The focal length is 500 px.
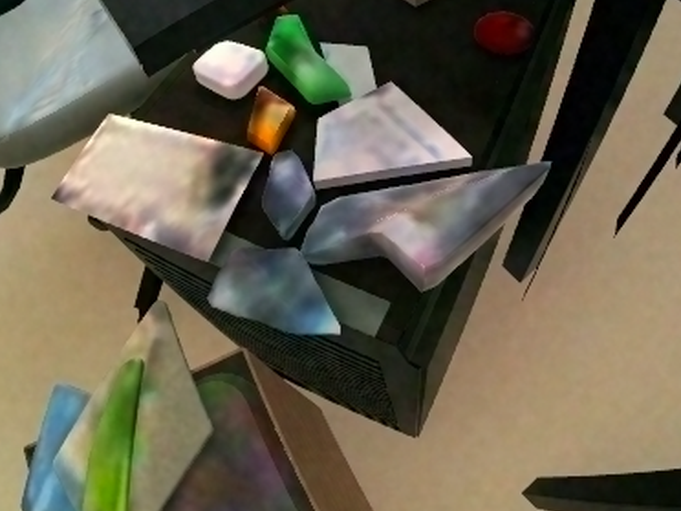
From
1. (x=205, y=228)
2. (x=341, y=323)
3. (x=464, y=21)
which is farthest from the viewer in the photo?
(x=464, y=21)

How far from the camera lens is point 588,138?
1.588ft

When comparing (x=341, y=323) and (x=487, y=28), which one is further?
(x=487, y=28)

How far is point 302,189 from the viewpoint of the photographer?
0.268m

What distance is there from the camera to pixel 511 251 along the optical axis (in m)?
0.813

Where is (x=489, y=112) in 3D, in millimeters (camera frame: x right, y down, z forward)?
(94, -91, 296)

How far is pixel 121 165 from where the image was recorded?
30.7 centimetres

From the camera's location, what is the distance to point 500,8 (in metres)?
0.342

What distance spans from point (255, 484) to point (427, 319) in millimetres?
246

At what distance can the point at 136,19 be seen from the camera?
8.6 centimetres

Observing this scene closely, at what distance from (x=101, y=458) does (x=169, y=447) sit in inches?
2.70

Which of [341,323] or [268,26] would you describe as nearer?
[341,323]

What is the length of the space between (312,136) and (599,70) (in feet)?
0.998

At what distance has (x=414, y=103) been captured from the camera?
0.294 metres

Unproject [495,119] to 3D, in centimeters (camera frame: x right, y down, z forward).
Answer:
(9.6, -8.6, 29.3)

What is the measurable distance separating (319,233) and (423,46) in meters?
0.172

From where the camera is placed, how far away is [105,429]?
413mm
